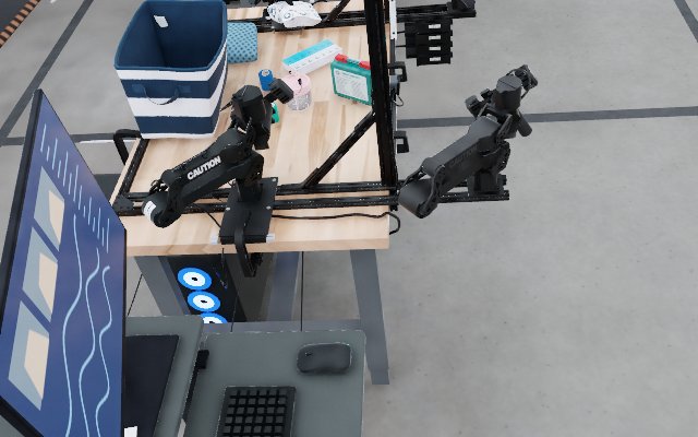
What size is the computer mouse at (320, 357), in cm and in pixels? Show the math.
Actual size ≈ 11.1 cm
Opposite edges: (296, 358), (351, 356)
Size in the image = √((351 - 296)² + (358 - 356)²) = 55 px
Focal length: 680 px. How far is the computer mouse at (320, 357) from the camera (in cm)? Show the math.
Distance = focal length × actual size / size in the image = 680 × 11.1 / 55 = 137.2 cm
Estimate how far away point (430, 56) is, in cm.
248.3
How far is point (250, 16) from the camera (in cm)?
255.5
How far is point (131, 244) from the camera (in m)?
1.763
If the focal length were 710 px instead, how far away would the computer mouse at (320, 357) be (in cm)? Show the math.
Distance = focal length × actual size / size in the image = 710 × 11.1 / 55 = 143.3 cm
